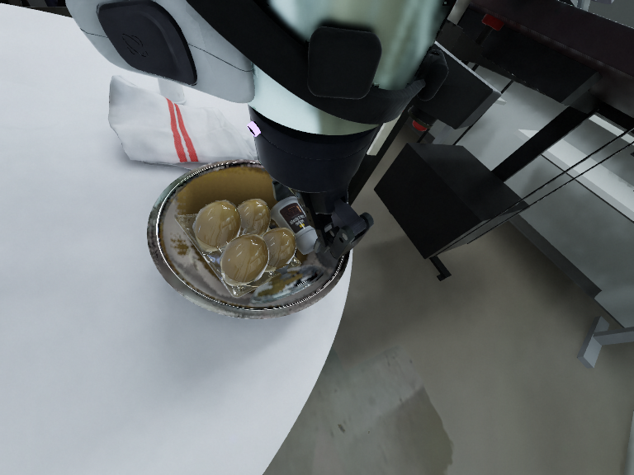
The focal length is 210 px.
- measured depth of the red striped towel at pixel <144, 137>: 291 millimeters
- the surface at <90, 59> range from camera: 402 millimeters
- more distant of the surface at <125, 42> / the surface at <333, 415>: the surface at <333, 415>
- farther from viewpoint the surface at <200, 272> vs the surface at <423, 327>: the surface at <423, 327>
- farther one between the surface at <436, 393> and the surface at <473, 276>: the surface at <473, 276>
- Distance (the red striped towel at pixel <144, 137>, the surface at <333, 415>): 1026 millimeters
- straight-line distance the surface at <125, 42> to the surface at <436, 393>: 1356 millimeters
